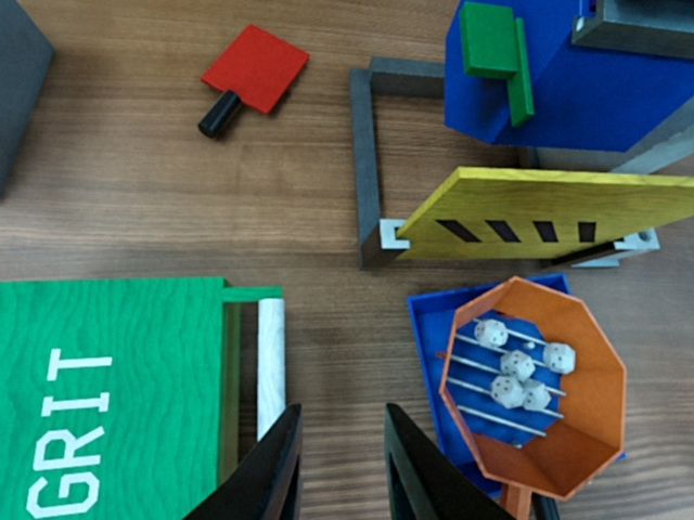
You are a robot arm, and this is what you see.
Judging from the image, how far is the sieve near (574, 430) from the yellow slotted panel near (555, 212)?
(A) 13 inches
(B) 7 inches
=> B
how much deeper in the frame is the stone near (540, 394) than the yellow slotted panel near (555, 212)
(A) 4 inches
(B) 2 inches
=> B
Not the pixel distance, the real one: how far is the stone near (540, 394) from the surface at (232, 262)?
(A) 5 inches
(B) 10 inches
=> B
